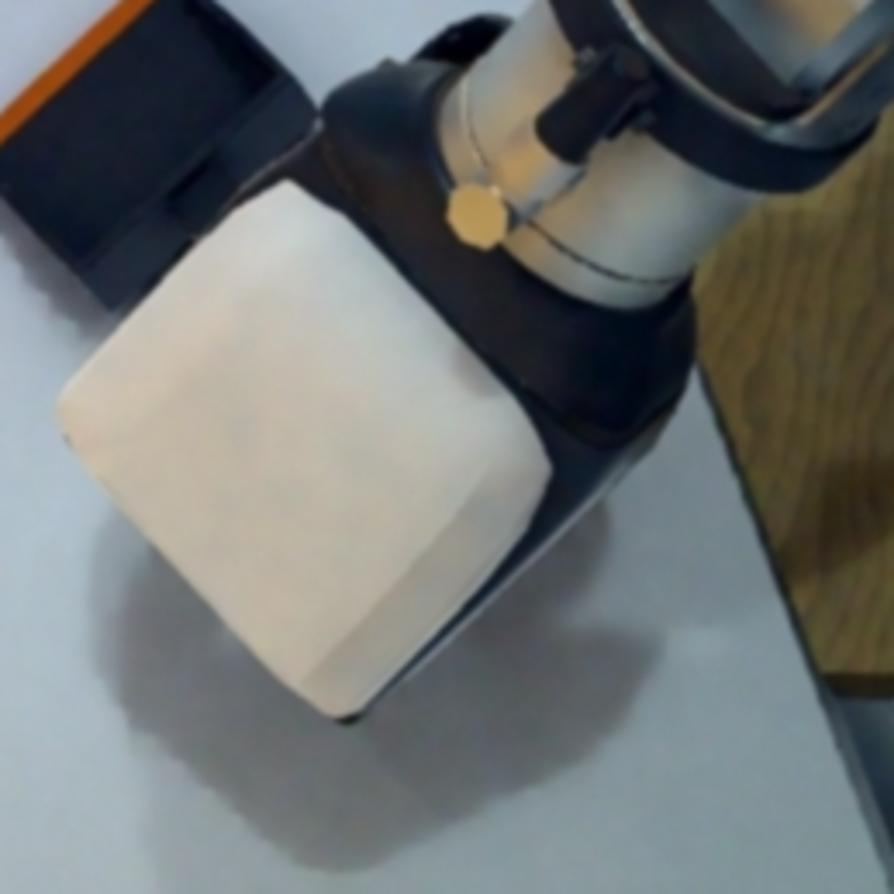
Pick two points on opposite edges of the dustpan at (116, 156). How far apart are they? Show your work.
True size ≈ 6.2 cm
Opposite edges: (34, 233), (251, 31)
Size in pixels = sqrt((251 - 34)^2 + (233 - 31)^2) = 296 px
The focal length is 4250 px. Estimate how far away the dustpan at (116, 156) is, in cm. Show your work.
Distance = focal length * true size / size in pixels = 4250 * 6.2 / 296 = 89.0 cm
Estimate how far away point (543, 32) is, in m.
0.705
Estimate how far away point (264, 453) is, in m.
0.755
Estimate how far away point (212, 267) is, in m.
0.752
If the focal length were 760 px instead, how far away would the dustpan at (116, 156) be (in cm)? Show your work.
Distance = focal length * true size / size in pixels = 760 * 6.2 / 296 = 15.9 cm
